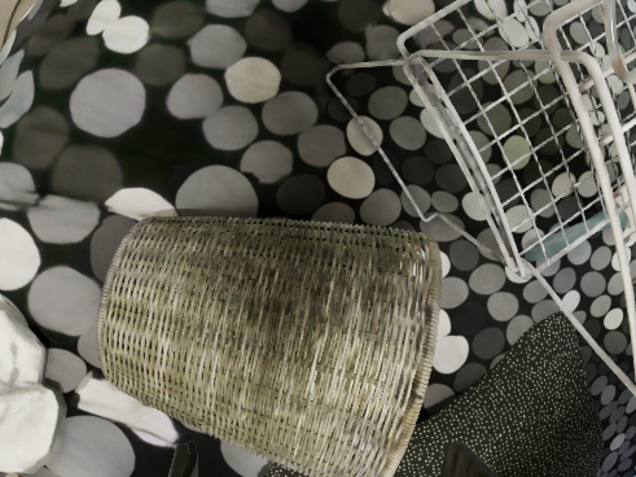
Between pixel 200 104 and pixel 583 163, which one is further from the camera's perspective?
pixel 583 163

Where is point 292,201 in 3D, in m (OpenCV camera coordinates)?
(-0.028, -0.041, 0.523)

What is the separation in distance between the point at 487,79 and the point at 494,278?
0.256 meters

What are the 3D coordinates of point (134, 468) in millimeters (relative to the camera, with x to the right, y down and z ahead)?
(-262, 326, 576)

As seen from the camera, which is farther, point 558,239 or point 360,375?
point 558,239

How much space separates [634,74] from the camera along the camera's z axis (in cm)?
9.2

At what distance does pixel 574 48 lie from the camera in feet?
1.611

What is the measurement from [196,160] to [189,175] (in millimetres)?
18

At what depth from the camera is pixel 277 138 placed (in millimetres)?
502

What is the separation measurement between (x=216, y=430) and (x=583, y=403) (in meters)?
0.523

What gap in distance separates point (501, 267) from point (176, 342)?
43.5cm

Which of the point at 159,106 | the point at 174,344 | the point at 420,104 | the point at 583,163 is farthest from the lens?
the point at 583,163

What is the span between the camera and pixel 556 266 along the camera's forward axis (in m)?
0.597

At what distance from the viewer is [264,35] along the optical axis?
45.6cm

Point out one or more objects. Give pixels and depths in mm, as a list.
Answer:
- wire shelf [617,231]: 200 mm
- white wire rack [499,215]: 396 mm
- woven basket [308,403]: 338 mm

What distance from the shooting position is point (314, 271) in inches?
14.78

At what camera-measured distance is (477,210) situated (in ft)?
1.891

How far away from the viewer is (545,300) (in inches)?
24.23
